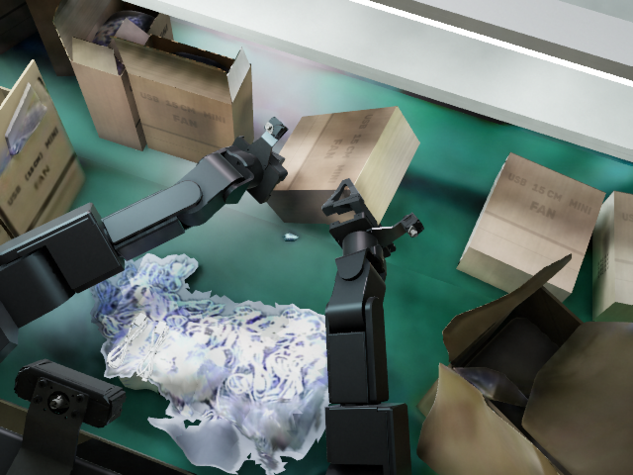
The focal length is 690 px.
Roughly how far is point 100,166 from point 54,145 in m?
0.18

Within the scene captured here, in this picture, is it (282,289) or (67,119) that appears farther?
(67,119)

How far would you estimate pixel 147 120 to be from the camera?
4.318 ft

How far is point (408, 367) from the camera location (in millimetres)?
1231

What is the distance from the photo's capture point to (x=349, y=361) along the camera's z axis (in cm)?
99.0

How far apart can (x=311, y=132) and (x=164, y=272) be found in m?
0.38

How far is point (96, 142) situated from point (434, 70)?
2.739 feet

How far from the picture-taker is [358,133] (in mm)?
1229

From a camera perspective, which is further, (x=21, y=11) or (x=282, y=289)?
(x=21, y=11)

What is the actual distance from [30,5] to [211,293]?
0.64 meters

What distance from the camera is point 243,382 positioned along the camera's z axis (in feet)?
3.61

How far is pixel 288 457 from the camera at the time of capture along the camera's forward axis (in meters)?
1.15

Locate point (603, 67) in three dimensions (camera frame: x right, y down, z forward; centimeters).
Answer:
(24.2, -14.3, 58.4)

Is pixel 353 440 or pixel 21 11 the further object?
pixel 21 11

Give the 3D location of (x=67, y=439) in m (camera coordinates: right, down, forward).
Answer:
(-0.223, 0.181, 0.620)

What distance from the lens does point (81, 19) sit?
120.2cm

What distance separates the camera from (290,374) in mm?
1100
